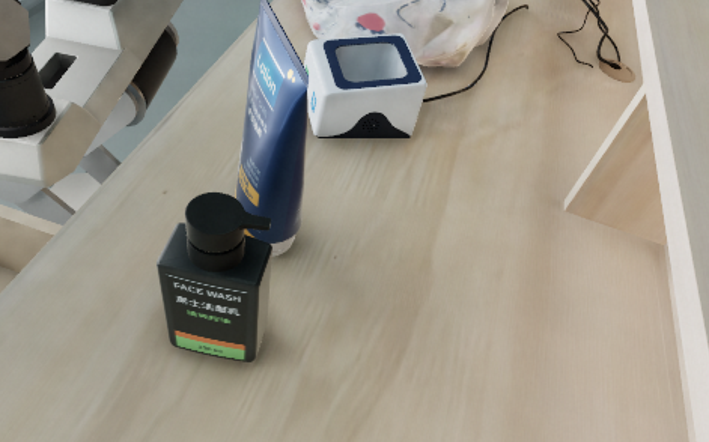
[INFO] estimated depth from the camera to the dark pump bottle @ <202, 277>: 12.7 inches
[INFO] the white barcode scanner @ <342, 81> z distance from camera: 21.6 inches
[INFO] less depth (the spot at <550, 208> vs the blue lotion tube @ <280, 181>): the blue lotion tube @ <280, 181>
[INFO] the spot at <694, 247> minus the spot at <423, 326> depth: -5.9 inches
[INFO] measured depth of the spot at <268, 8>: 13.8 inches
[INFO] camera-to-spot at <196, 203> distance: 12.2 inches
